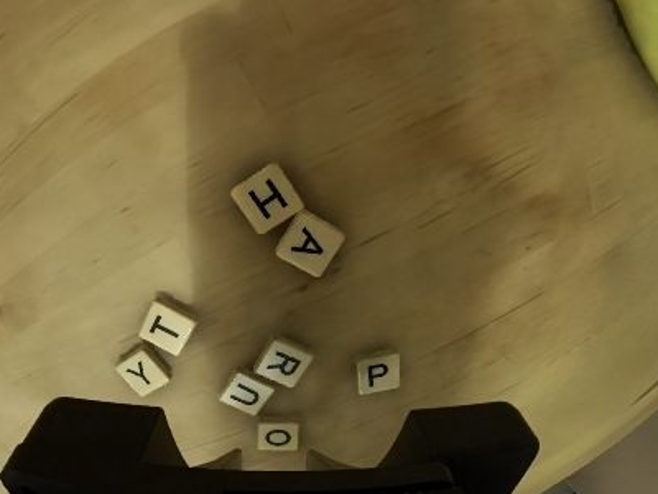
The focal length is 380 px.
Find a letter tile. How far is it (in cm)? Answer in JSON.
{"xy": [308, 242], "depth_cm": 13.2}
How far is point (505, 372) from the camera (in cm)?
16.3
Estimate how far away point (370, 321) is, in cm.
15.0
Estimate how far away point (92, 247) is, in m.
0.136
